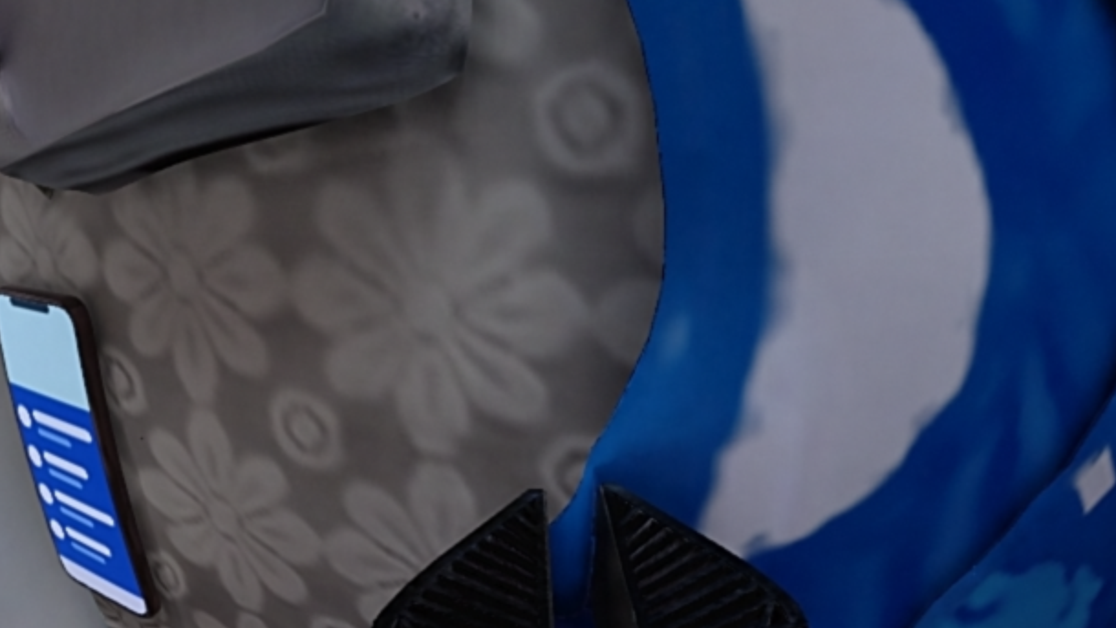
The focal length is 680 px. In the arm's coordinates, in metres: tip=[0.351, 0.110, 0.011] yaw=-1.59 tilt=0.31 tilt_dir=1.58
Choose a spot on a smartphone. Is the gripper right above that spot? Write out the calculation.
Smartphone: at (42, 400)
Spot straight below the gripper: (623, 408)
Gap right in the image ~ -0.257 m
Gap up in the image ~ -0.039 m
Image right, in the arm's axes = (cos(yaw), sin(yaw)) = (cos(-1.59), sin(-1.59)) = (-0.019, -1.000)
Image up, in the arm's axes = (-sin(yaw), cos(yaw)) = (1.000, -0.019)
Move = gap right * image right + gap up * image up = -0.257 * (-0.019, -1.000) + (-0.039) * (1.000, -0.019) = (-0.034, 0.258) m
Target = tip + move = (0.351, 0.110) + (-0.034, 0.258) = (0.317, 0.368) m
Distance to move = sqrt((-0.034)**2 + 0.258**2) = 0.260 m
Lined up (within 0.02 m)? 0.260 >= 0.02, so no
